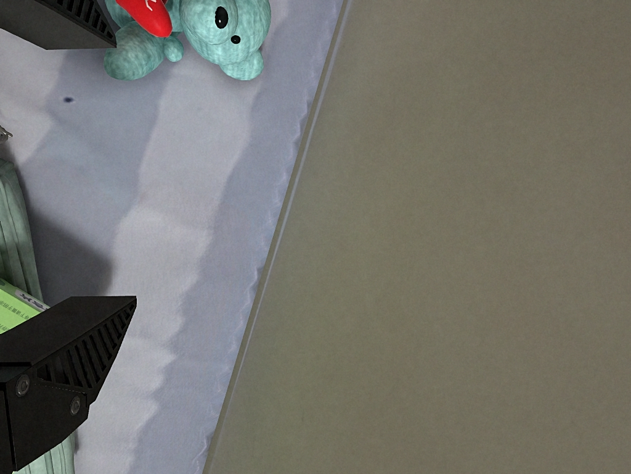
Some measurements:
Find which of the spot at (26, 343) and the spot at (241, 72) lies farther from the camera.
spot at (241, 72)
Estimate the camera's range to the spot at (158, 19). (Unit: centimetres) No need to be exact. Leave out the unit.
24
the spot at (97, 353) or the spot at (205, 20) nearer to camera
spot at (97, 353)
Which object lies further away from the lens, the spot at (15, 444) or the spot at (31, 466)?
spot at (31, 466)
